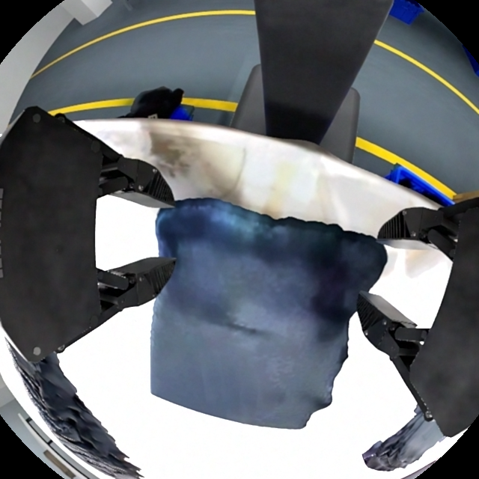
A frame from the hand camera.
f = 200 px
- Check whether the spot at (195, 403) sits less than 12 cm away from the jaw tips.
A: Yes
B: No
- B
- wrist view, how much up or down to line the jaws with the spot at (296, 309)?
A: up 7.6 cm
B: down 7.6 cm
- B
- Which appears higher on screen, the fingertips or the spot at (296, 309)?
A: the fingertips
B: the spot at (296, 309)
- A
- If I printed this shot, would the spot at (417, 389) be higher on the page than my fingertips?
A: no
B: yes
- A
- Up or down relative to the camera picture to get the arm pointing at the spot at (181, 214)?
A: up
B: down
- A
